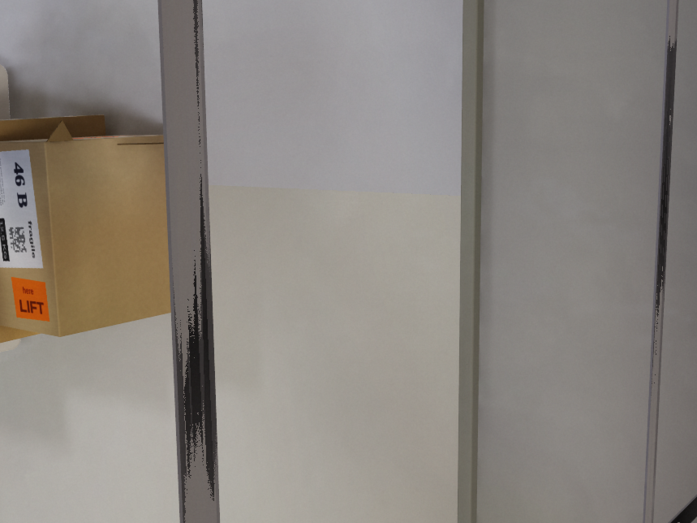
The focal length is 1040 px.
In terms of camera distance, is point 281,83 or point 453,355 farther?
point 281,83

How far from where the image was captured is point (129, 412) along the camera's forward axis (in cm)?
167.1

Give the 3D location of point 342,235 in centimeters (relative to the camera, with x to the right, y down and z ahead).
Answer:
(-0.9, -3.5, 138.1)

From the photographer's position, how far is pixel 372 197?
1.345m

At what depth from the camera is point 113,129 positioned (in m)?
1.605

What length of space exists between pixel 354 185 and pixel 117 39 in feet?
1.577

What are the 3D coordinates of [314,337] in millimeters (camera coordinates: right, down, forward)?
(-47, 105, 1430)

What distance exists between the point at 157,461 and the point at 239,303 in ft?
1.101

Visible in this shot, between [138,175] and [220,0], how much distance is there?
0.267m

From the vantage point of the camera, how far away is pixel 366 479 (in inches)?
55.52

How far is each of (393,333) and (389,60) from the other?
0.347 metres

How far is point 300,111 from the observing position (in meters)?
1.394

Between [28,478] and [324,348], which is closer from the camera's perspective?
[324,348]

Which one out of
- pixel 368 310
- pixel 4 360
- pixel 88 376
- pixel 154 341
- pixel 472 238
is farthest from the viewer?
pixel 4 360

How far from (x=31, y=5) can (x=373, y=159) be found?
2.307 ft

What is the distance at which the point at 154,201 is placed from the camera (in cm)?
146.4

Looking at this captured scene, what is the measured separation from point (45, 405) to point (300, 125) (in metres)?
0.753

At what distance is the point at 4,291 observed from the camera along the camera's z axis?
4.665 feet

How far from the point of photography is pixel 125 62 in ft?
5.152

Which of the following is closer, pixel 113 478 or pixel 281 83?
pixel 281 83

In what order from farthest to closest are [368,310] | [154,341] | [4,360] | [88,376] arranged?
1. [4,360]
2. [88,376]
3. [154,341]
4. [368,310]

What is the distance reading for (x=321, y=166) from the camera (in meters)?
1.385

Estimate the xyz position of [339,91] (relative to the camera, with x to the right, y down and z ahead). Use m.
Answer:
(-0.012, -0.220, 1.354)
